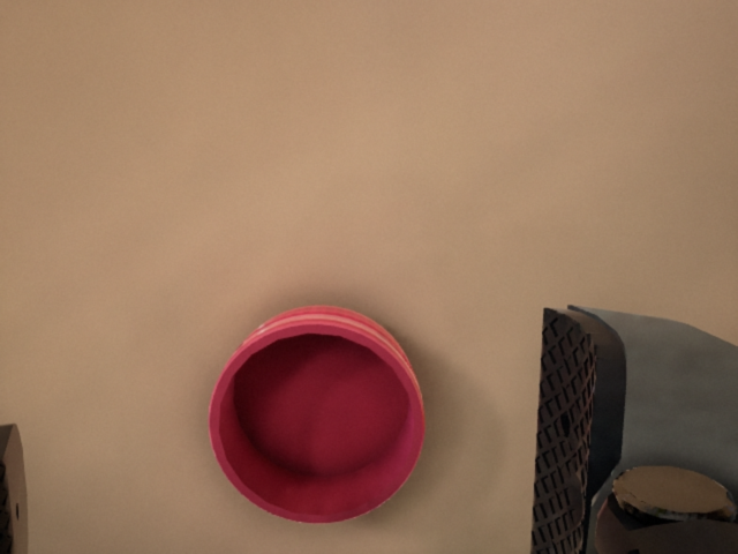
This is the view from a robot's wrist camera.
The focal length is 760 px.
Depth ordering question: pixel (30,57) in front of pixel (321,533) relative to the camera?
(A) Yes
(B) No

A

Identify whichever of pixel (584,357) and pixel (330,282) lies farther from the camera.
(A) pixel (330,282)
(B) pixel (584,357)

A

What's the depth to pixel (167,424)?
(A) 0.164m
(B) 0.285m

A

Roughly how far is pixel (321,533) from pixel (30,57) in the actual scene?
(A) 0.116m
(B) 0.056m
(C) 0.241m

A

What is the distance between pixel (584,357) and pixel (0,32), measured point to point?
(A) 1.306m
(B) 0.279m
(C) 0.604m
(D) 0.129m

D

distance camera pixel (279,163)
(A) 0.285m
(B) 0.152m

B

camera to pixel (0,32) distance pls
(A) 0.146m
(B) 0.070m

A

